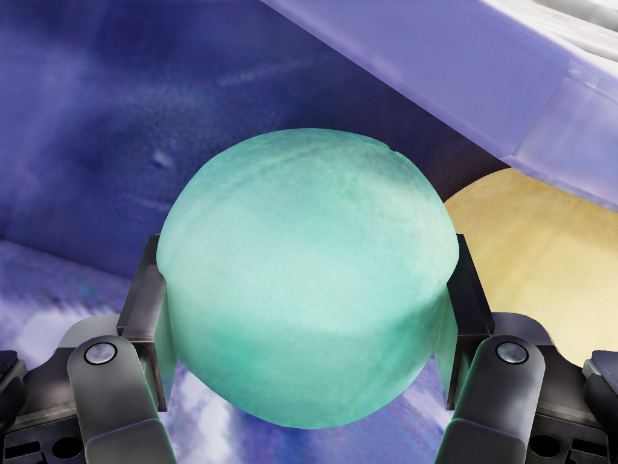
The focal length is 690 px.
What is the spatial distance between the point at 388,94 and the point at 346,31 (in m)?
0.13

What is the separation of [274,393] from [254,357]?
10mm

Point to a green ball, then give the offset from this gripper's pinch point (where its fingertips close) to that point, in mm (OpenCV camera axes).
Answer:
[286, 253], offset (-4, -2, -41)

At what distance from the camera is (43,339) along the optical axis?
178 millimetres

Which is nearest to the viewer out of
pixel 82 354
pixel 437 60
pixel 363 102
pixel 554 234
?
pixel 437 60

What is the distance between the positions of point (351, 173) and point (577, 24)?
141 mm

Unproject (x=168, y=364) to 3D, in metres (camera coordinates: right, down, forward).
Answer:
(-0.029, 0.027, 0.142)

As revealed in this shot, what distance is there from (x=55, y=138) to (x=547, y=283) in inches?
5.17

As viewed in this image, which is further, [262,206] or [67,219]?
[67,219]

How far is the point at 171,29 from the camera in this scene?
0.17 metres

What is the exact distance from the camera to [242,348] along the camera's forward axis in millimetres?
135

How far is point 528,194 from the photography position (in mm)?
185

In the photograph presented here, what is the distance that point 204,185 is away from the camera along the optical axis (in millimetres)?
142

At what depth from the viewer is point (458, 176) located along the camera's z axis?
21.9 centimetres

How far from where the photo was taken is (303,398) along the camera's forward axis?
0.458 feet

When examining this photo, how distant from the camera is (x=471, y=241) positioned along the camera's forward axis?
0.19m

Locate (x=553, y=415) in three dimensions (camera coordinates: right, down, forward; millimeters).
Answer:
(42, 31, 118)

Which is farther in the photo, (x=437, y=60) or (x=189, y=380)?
(x=189, y=380)
